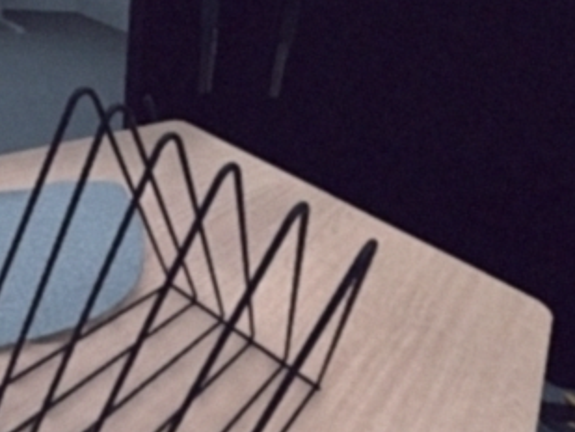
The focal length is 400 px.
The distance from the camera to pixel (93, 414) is 22 cm.
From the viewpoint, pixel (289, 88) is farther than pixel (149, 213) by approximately 150 cm.
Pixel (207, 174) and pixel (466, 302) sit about 35 cm from each other.
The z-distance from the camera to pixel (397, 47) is 173 cm.
